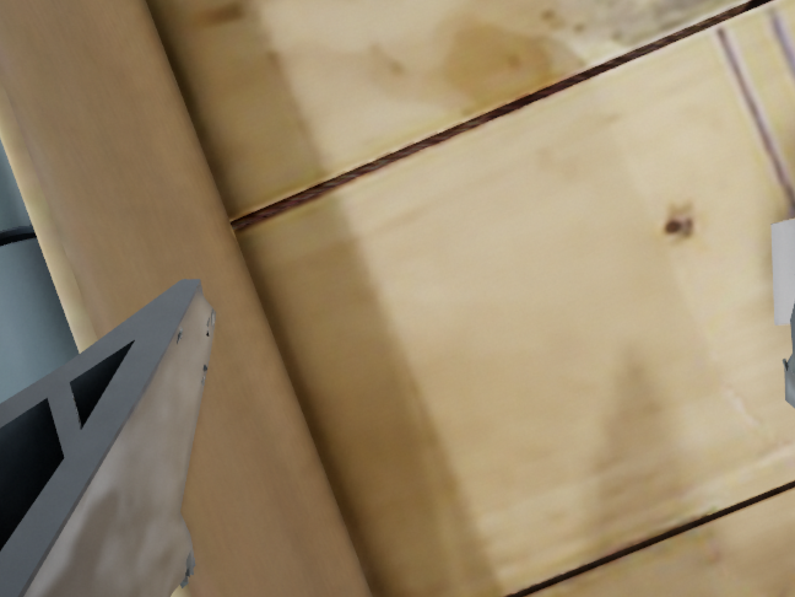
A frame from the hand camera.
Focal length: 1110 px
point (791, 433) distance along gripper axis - 0.124 m
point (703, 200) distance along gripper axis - 0.163 m
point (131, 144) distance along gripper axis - 0.122 m
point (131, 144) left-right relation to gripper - left
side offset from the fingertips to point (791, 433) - right 0.076 m
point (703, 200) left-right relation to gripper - right
